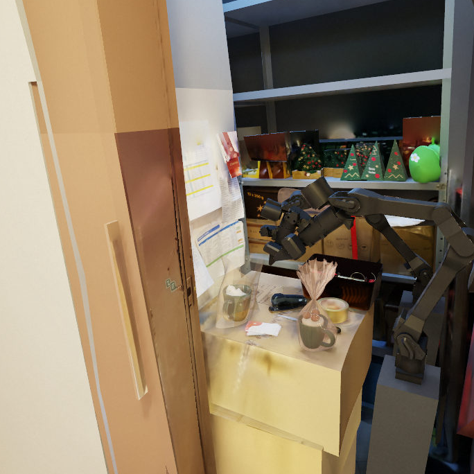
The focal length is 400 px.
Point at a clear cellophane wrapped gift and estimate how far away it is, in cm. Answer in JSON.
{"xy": [314, 315], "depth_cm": 109.5}
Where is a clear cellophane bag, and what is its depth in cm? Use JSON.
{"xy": [239, 287], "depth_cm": 112.6}
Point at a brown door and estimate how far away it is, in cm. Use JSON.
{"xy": [127, 183], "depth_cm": 82.1}
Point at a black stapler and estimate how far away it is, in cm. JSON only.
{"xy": [278, 300], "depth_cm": 134.5}
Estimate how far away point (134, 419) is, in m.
1.074
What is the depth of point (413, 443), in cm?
100.8
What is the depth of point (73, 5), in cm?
73.0
